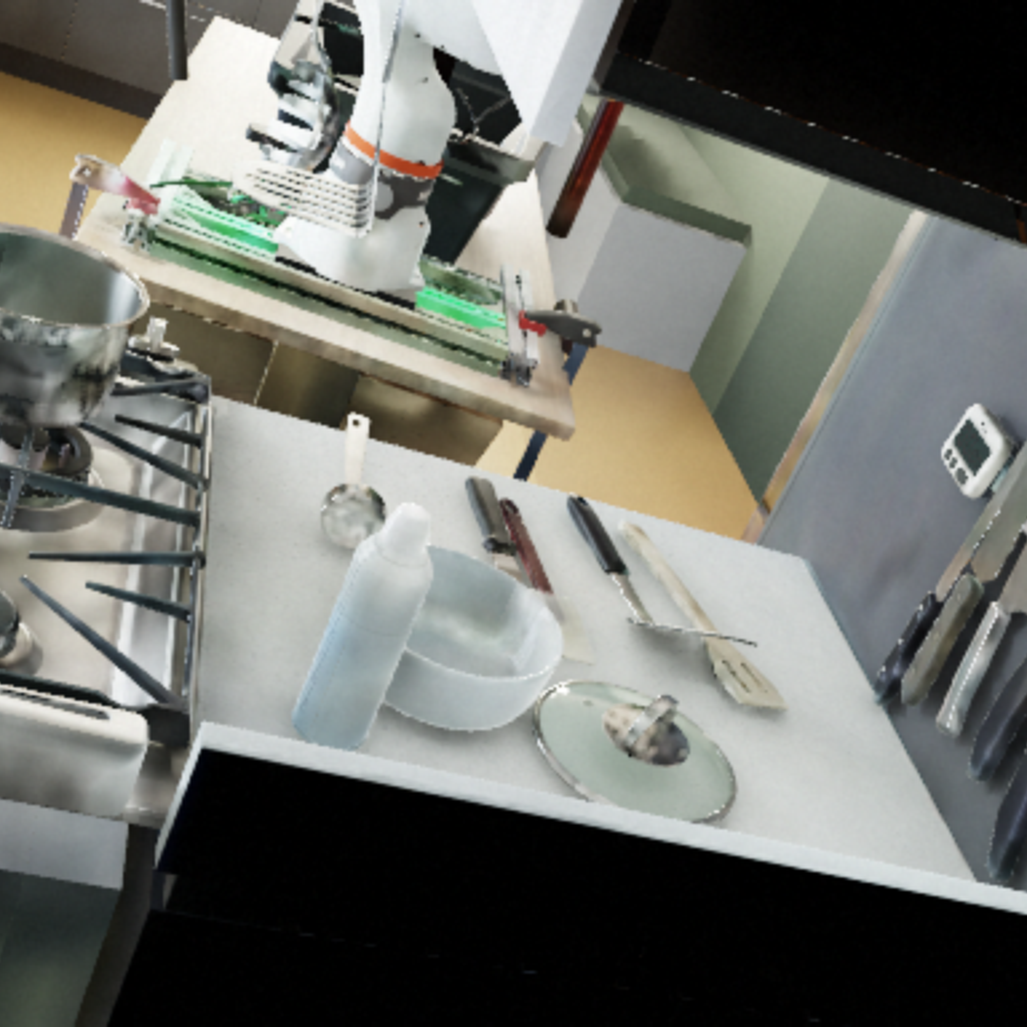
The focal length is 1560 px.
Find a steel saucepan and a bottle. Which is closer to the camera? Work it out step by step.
Steel saucepan: pixel (46, 357), depth ≈ 120.8 cm
Bottle: pixel (397, 587), depth ≈ 105.3 cm
Compare the depths: 105.3 < 120.8
Closer to the camera: bottle
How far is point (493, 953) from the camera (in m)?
1.047
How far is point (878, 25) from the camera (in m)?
0.759
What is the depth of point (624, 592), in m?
1.485
